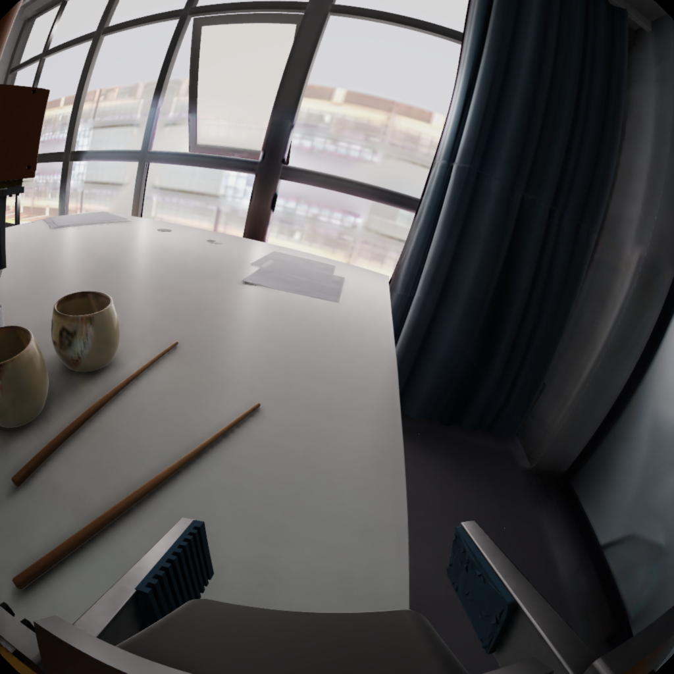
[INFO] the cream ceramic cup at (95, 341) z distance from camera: 9.2 inches
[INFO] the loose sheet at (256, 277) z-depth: 24.7 inches
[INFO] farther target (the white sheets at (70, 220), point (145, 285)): the white sheets at (70, 220)
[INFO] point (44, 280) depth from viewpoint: 14.8 inches
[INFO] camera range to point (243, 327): 16.6 inches
